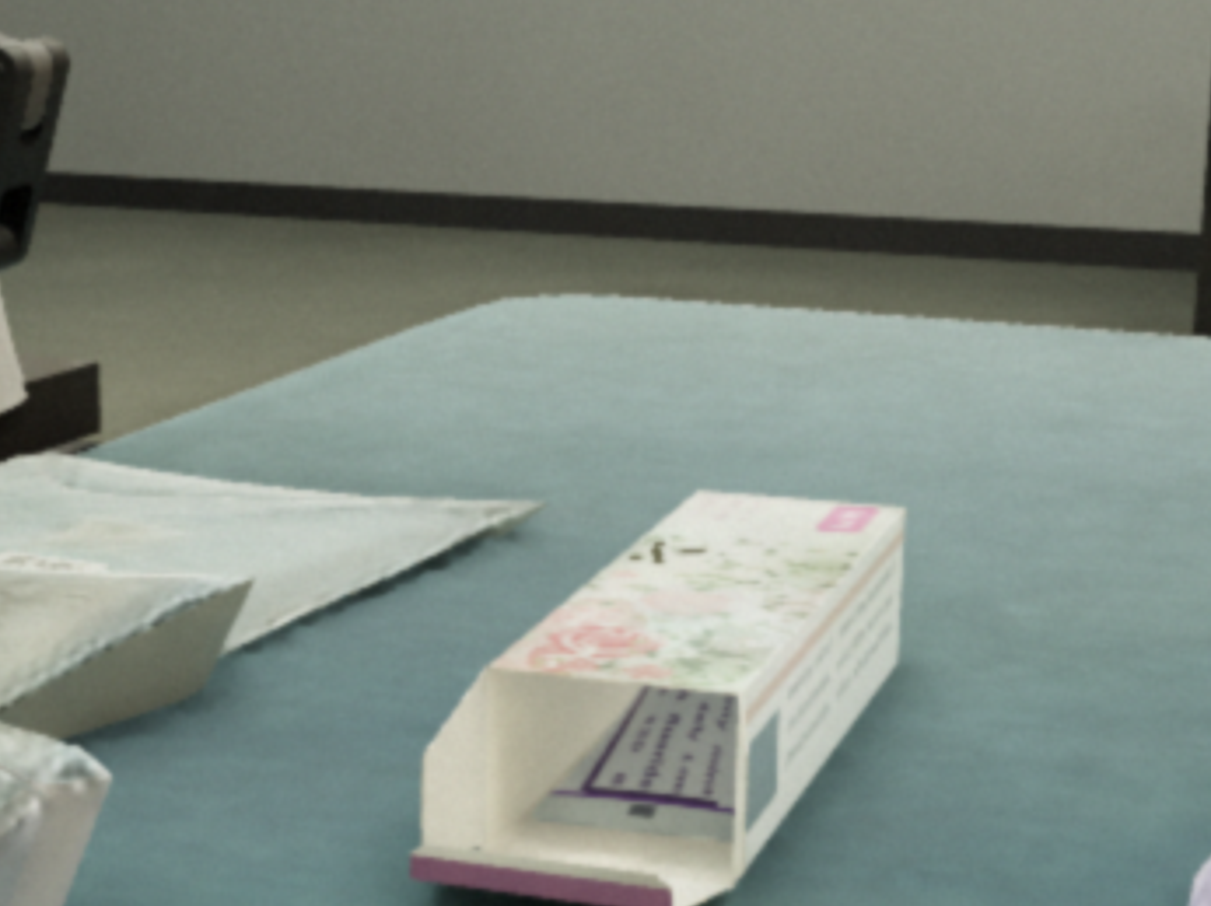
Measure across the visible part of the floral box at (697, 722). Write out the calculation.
True size ≈ 7.1 cm
Opposite edges: (549, 614), (797, 796)
Apparent size = √((797 - 549)² + (796 - 614)²) = 308 px
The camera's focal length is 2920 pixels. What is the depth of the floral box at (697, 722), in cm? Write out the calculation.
Depth = focal length · true size / apparent size = 2920 · 7.1 / 308 = 67.3 cm
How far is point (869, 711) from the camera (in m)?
0.756
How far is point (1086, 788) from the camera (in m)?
0.695
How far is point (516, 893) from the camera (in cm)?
63.3
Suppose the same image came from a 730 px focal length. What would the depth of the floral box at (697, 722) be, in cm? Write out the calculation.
Depth = focal length · true size / apparent size = 730 · 7.1 / 308 = 16.8 cm
